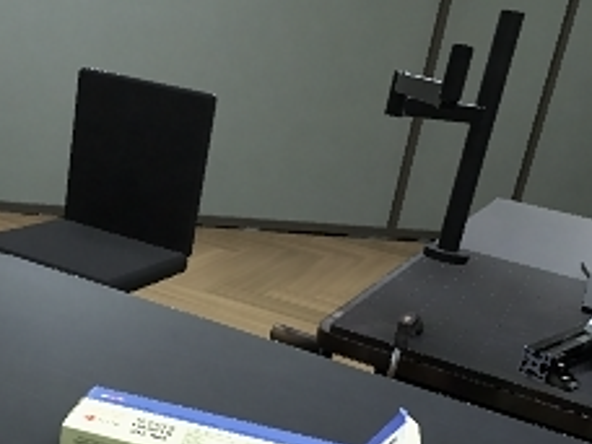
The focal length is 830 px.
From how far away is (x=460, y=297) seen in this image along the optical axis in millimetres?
1167

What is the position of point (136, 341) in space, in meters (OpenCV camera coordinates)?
(-0.163, 0.121, 0.821)

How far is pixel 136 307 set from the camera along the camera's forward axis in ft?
3.018

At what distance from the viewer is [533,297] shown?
1246 millimetres

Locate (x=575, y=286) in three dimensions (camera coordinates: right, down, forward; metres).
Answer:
(0.433, 0.109, 1.364)

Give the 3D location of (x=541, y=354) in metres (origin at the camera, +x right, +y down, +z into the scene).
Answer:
(0.254, 0.142, 0.895)

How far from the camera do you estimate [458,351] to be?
0.937 meters

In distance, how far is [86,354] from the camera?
2.503ft

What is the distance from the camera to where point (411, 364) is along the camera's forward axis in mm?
911

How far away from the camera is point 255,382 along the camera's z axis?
0.779 metres

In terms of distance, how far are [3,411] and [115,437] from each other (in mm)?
142

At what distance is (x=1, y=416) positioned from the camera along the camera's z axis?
2.003 feet

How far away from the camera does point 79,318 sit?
0.852 metres
